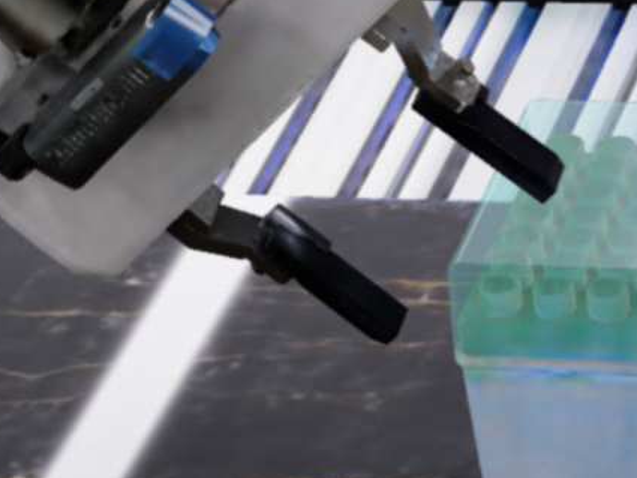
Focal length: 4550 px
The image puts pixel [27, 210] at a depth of 5 feet.
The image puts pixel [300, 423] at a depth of 6 feet.
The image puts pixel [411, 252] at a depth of 6 feet.
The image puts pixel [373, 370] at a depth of 6 feet.
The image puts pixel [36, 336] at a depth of 6 feet.
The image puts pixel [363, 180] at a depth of 6 feet.
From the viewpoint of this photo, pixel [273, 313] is 6 feet away.
